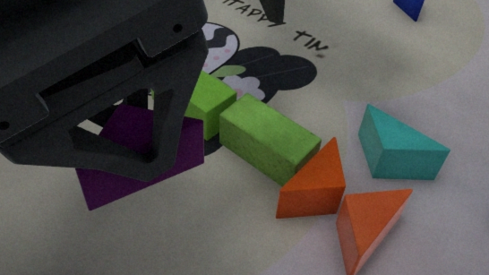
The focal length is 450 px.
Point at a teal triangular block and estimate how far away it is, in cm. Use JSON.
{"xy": [390, 155], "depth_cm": 26.5}
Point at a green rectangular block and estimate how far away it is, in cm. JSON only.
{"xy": [243, 124], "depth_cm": 27.7}
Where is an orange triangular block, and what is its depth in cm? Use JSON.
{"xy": [323, 178], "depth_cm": 24.7}
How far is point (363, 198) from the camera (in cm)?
23.7
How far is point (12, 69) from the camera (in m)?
0.097
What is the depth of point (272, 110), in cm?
28.6
